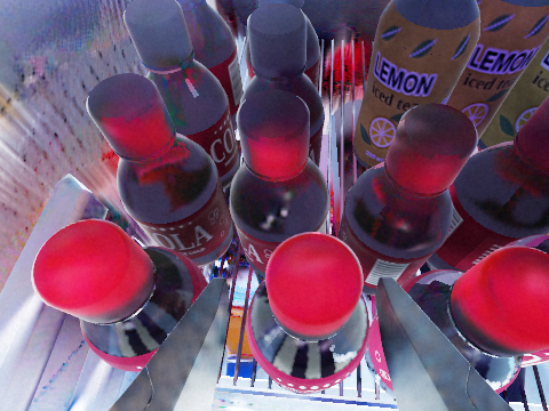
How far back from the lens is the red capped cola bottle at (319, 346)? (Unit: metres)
approximately 0.116 m
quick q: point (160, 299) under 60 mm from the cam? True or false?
false
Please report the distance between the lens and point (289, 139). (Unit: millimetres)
approximately 120 mm
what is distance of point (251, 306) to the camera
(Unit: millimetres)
approximately 138 mm
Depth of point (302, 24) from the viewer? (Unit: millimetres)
approximately 151 mm
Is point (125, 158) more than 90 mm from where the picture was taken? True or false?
true
